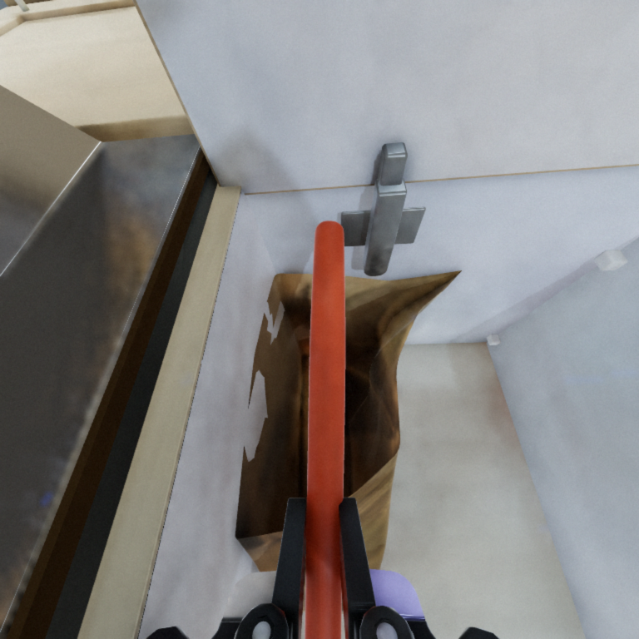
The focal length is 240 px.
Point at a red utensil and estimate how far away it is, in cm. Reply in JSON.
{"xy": [325, 235], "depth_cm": 12.8}
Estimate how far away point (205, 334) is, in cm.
10.2
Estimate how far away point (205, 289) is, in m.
0.113
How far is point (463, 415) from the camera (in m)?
0.337
